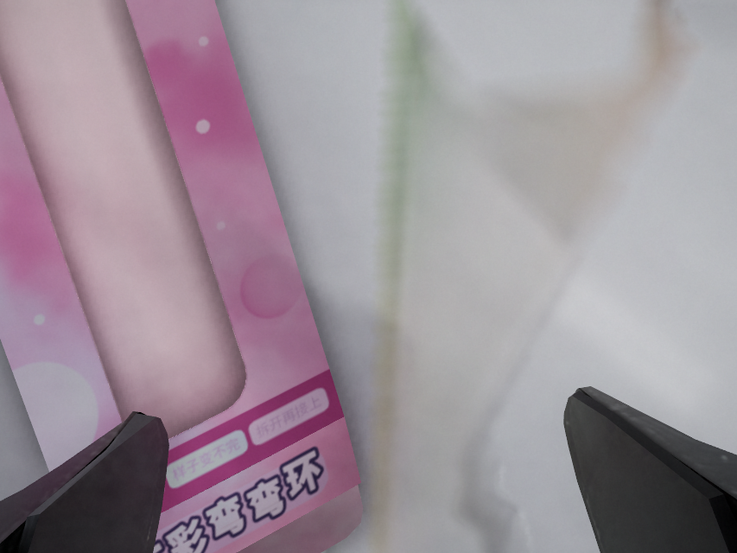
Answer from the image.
The surface at (568, 144) has a depth from the camera of 211 mm.
Along the camera's viewing axis, the surface at (723, 422) is 219 mm out.
In the depth comparison of the surface at (422, 514) and the surface at (289, 289), the closer one is the surface at (289, 289).
Looking through the camera, the surface at (432, 375) is about 210 mm away.
The z-distance from the camera to the surface at (605, 276) is 214 mm.
In camera coordinates, the surface at (541, 338) has a depth of 213 mm.
